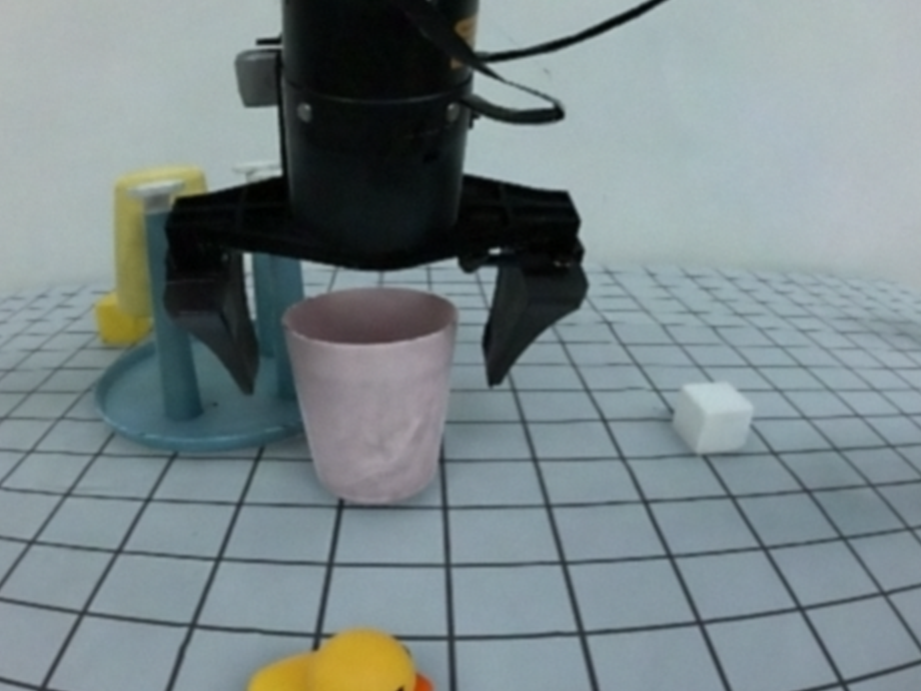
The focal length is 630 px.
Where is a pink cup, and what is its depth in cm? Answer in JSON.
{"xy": [398, 358], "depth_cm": 23.7}
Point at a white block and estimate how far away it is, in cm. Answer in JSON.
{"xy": [714, 418], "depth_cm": 29.5}
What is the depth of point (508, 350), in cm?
24.6
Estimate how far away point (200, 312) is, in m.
0.206
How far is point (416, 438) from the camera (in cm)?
26.2
